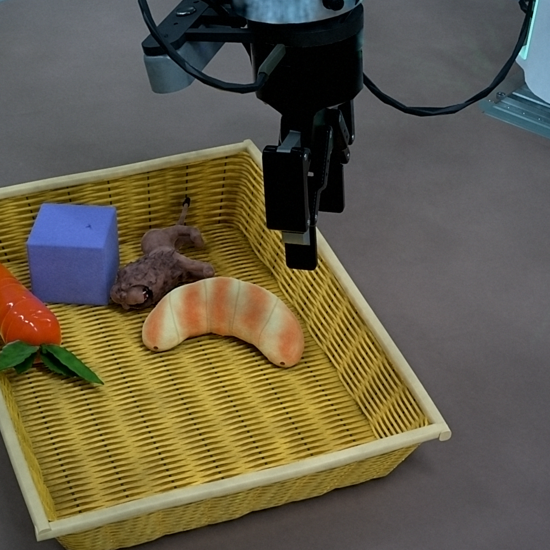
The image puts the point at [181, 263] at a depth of 1051 millimetres.
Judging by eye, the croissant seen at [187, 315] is 1004 millimetres from the camera.
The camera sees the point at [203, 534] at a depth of 862 millimetres.
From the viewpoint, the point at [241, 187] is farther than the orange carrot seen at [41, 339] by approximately 170 millimetres.
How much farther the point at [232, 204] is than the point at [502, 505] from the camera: 259 millimetres.
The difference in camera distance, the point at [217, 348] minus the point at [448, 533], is 149 millimetres.
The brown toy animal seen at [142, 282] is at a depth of 1026 millimetres.
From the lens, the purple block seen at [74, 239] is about 1026 millimetres away.
